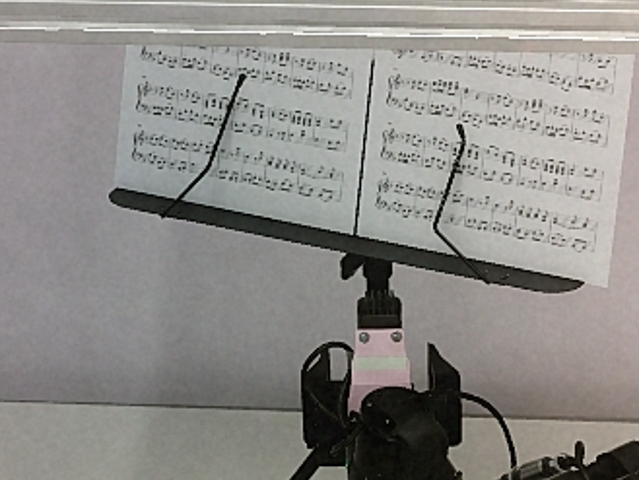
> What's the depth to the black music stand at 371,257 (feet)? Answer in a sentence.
Measured from the camera, the black music stand at 371,257 is 11 feet away.
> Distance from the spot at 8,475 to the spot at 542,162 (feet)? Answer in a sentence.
Taking depth into account, the spot at 542,162 and the spot at 8,475 are 3 feet apart.
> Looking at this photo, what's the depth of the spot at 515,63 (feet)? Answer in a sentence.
In camera coordinates, the spot at 515,63 has a depth of 11 feet.
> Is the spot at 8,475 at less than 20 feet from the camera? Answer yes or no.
Yes
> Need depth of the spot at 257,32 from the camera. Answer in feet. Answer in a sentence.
The spot at 257,32 sits 9 feet from the camera.
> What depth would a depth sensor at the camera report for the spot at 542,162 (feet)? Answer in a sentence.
The distance from the camera to the spot at 542,162 is 11 feet.
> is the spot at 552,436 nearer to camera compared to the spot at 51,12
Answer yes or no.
No
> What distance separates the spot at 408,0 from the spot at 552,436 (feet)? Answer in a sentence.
As the crow flies, the spot at 408,0 to the spot at 552,436 is 5 feet.
